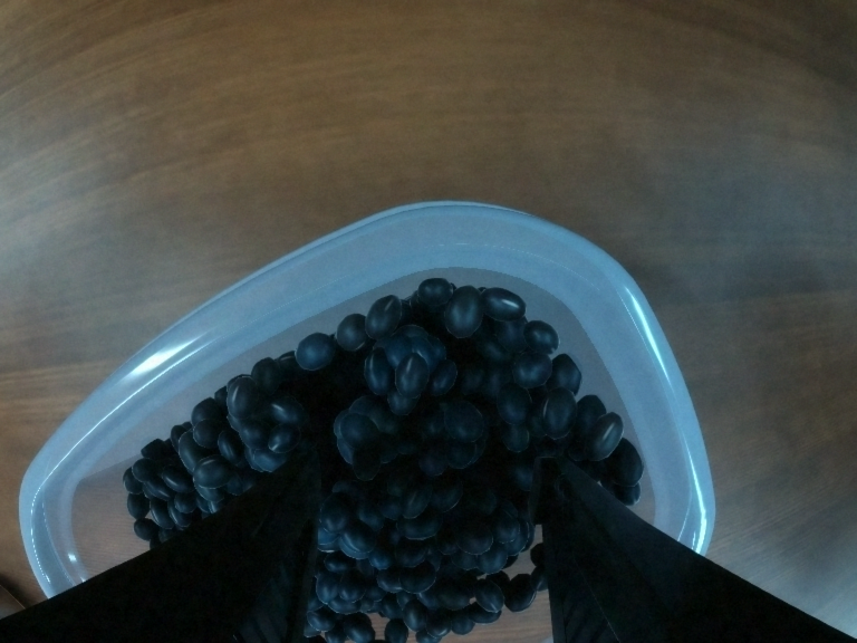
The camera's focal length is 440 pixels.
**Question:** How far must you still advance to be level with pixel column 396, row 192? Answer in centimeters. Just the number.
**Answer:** 7.0

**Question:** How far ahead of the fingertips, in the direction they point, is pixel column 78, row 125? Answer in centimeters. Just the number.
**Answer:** 7.1

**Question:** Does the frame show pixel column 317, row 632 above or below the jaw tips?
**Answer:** Below

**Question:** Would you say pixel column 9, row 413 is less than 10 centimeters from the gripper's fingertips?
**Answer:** No

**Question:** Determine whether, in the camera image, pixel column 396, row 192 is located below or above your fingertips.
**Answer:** Above

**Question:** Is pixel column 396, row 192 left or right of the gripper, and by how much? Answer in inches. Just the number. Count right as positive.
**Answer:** -0.4

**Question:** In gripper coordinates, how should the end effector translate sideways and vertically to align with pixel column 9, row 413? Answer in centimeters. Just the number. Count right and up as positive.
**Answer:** [-19.6, -2.4]

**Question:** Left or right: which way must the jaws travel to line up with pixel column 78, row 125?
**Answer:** left

